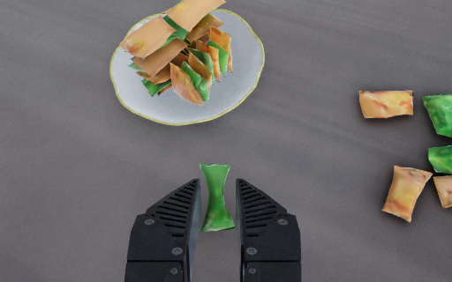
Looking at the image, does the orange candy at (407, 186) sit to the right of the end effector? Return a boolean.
True
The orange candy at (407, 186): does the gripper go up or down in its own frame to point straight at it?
down
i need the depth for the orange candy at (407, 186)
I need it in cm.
24.9
